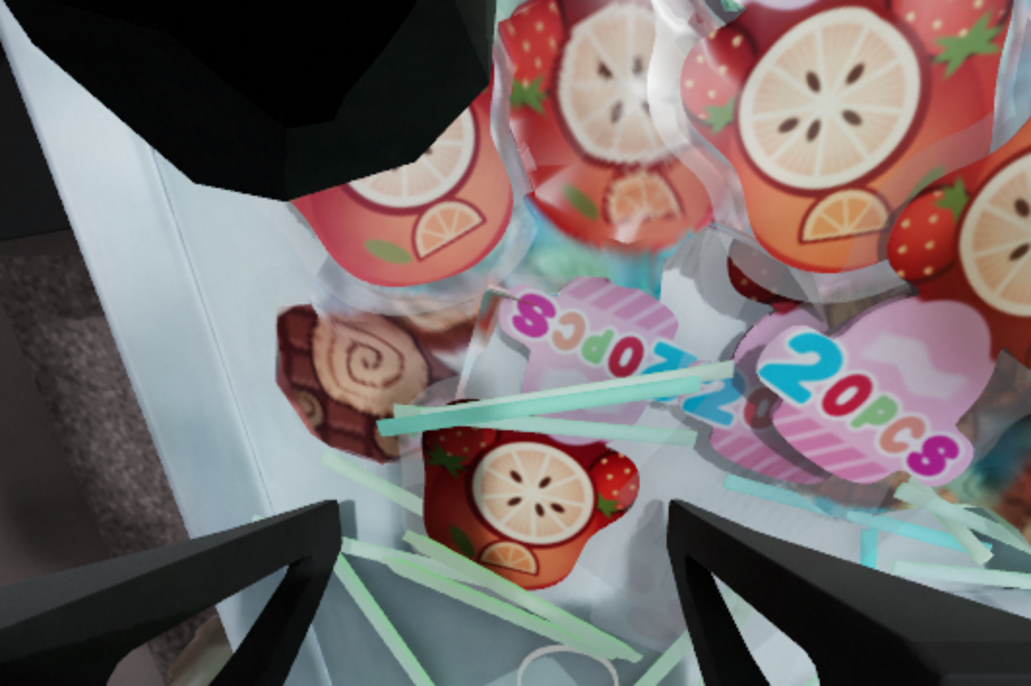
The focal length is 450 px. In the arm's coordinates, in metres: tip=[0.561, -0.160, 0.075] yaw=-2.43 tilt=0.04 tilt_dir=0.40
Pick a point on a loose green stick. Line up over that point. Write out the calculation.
Loose green stick: at (376, 615)
Where the gripper would land: (506, 508)
Error right in the image ≈ -0.040 m
Error up in the image ≈ -0.039 m
Image right, in the arm's axes = (cos(yaw), sin(yaw)) = (cos(-2.43), sin(-2.43)) = (-0.757, -0.653)
Image up, in the arm's axes = (-sin(yaw), cos(yaw)) = (0.653, -0.757)
Move = error right · image right + error up · image up = -0.040 · (-0.757, -0.653) + (-0.039) · (0.653, -0.757) = (0.005, 0.056) m
New position = tip + move = (0.561, -0.160) + (0.005, 0.056) = (0.566, -0.104) m
Length of the move = √(0.005² + 0.056²) = 0.056 m
Lined up to begin with (within 0.02 m)? 0.056 ≥ 0.02, so no
